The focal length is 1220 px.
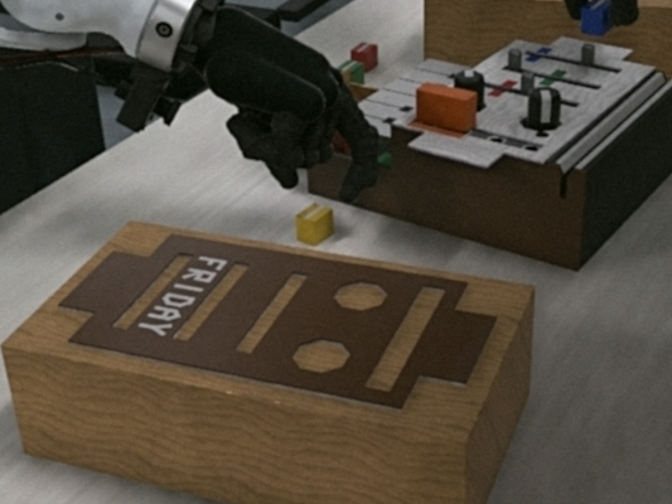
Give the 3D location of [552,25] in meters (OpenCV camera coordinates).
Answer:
(0.202, -0.210, 1.135)

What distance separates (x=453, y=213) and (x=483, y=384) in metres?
0.296

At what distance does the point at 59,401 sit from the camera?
0.681m

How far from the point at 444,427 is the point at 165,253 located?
23.4cm

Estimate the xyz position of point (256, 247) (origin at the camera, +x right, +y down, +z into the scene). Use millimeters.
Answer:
(-49, -3, 751)

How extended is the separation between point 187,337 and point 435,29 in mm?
589

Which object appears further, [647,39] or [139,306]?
[647,39]

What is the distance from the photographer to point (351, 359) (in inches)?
25.43

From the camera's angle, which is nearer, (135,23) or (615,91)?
(135,23)

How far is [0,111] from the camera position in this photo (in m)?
1.109

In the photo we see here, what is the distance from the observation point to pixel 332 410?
614mm

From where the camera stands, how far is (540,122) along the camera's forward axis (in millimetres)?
878

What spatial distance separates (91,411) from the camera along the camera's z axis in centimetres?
67.6

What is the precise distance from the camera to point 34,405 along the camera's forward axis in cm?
69.1

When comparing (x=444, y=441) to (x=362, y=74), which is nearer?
(x=444, y=441)

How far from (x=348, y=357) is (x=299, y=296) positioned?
0.067m

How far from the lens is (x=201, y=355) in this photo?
65.4 centimetres
